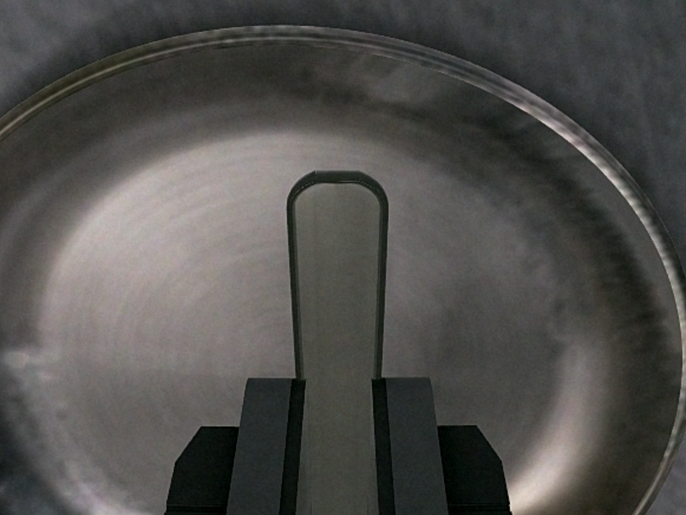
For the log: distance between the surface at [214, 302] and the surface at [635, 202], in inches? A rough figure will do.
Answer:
About 3 in
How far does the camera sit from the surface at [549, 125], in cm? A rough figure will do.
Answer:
About 13 cm
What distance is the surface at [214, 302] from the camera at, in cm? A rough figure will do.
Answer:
About 16 cm
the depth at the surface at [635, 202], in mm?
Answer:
About 131 mm
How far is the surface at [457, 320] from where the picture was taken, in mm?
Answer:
About 159 mm
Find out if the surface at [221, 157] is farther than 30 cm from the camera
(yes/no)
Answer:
No
